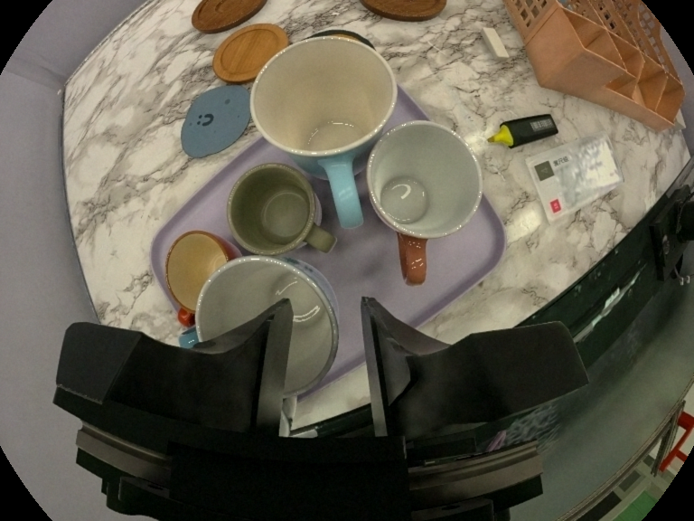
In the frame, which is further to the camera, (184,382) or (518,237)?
(518,237)

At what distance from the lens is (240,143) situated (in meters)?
0.236

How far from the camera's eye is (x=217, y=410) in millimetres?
55

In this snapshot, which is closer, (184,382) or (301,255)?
(184,382)

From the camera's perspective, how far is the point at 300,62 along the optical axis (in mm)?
141

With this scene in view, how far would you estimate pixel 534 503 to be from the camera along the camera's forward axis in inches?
9.75

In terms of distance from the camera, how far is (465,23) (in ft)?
0.707

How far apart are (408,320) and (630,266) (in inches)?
13.01

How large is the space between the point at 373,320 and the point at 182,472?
92 millimetres

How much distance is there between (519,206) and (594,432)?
1.295 feet

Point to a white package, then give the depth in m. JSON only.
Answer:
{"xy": [580, 167], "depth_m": 0.215}

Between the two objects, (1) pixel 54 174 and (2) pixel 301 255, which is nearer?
(2) pixel 301 255

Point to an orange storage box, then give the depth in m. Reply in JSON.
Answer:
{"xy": [562, 62], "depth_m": 0.163}

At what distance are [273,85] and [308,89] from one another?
39 millimetres

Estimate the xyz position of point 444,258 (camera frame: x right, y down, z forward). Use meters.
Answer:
(0.087, -0.002, 0.231)

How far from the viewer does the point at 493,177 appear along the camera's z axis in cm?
22.7

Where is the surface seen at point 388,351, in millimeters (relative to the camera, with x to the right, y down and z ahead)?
(13, 30, 85)

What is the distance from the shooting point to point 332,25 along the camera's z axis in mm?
224

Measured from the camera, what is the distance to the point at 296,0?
22.3 cm

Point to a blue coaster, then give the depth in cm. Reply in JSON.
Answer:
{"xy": [227, 119], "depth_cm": 23.2}

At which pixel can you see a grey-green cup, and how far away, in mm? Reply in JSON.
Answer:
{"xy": [267, 197], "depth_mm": 228}
